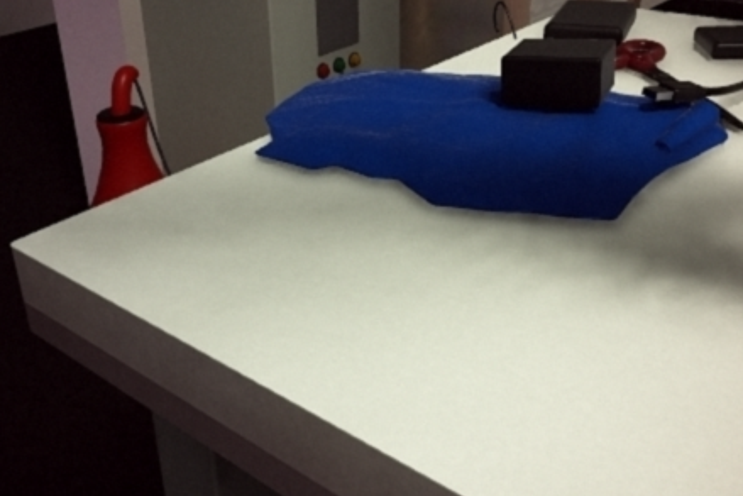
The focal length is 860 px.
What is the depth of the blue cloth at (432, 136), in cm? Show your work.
True size ≈ 24.1 cm
Edge pixels: (266, 119), (681, 162)
Apparent size = √((681 - 266)² + (162 - 119)²) = 417 px
Distance = focal length × true size / apparent size = 860 × 24.1 / 417 = 49.7 cm
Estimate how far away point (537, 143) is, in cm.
48.2
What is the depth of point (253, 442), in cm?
33.0
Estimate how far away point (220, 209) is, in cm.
44.4
